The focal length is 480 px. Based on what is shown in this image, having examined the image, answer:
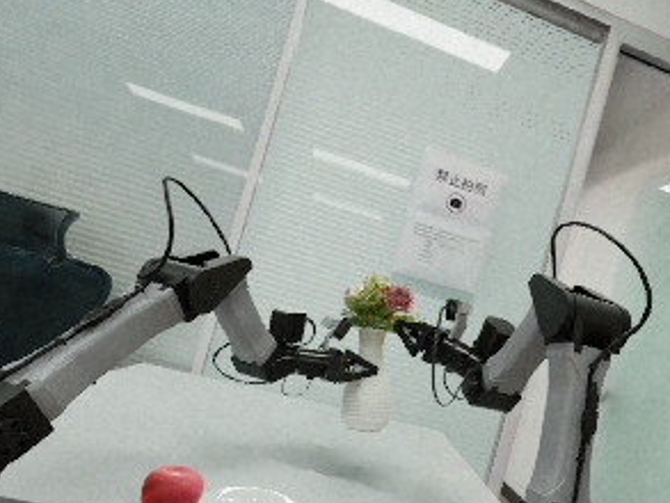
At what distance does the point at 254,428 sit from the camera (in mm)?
1131

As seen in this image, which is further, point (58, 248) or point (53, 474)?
point (58, 248)

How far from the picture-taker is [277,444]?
3.420 feet

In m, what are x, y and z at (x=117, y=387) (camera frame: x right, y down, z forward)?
(-0.525, 0.352, 1.245)

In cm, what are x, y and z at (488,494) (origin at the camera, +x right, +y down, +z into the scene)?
(34.6, 55.7, 98.3)

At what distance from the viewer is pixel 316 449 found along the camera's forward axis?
3.501 ft

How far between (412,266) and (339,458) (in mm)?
822

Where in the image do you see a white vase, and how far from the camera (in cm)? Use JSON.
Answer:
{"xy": [371, 408], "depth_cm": 89.3}

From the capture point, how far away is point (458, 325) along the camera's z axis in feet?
2.809

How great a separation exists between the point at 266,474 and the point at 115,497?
26.5 centimetres

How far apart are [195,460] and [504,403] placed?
548 mm

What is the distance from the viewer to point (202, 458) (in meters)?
0.870

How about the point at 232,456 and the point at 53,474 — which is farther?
the point at 232,456

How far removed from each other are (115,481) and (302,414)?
718mm

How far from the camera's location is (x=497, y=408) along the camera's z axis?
731mm

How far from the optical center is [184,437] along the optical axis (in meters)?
0.964

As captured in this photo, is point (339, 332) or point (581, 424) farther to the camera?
point (339, 332)

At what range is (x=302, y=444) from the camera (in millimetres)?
1081
